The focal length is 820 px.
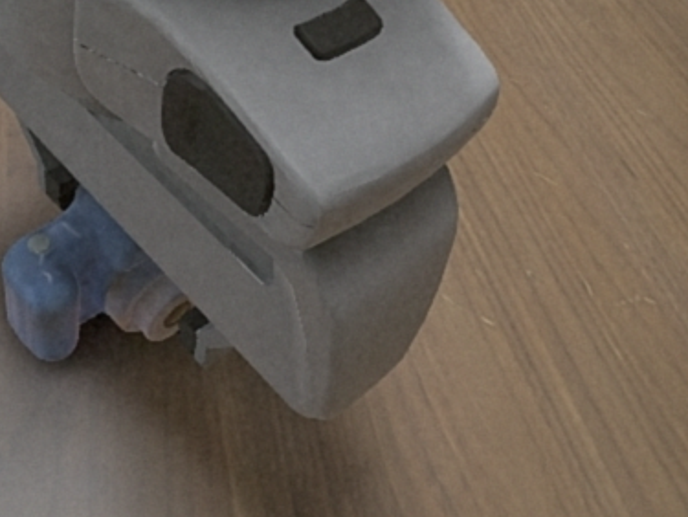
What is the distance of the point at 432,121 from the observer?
0.558 ft

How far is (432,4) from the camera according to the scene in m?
0.184

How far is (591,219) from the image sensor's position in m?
0.402

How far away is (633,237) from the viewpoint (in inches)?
15.73

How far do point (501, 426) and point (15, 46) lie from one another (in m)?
0.225

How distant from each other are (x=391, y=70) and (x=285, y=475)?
0.169m

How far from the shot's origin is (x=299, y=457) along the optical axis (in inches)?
11.69

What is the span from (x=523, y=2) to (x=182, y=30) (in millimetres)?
402

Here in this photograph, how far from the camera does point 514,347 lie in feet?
1.136

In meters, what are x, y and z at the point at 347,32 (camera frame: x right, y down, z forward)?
(0.001, -0.047, 0.166)

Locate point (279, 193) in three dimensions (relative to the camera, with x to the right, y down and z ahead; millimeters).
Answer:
(-12, -13, 157)

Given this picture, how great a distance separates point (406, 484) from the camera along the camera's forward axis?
30.0 centimetres

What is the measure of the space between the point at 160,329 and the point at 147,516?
0.062m

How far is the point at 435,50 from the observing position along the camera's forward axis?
0.178 meters

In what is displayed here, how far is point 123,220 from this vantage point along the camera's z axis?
24.4 centimetres

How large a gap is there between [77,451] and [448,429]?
13.4cm

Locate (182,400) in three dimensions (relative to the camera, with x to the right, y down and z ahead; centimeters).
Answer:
(-5.9, 5.1, 30.0)
